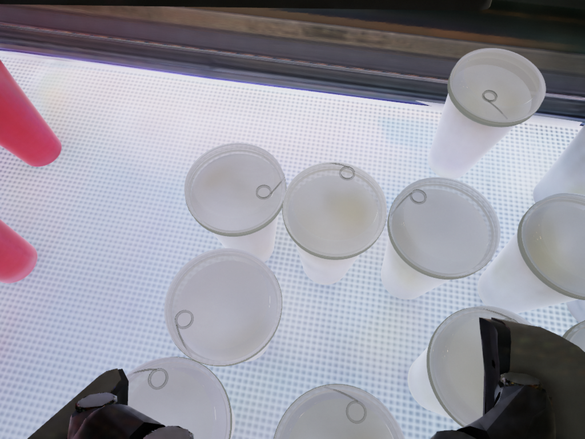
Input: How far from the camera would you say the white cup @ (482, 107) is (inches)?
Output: 14.8 inches from the camera.
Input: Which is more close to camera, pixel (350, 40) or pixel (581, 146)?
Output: That would be pixel (581, 146).
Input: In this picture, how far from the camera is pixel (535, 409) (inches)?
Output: The depth is 2.7 inches.
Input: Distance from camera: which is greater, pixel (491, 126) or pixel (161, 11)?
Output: Pixel (161, 11), it's more distant.
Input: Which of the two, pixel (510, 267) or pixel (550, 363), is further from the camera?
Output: Pixel (510, 267) is the more distant one.
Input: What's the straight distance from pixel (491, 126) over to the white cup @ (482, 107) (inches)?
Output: approx 1.1 inches
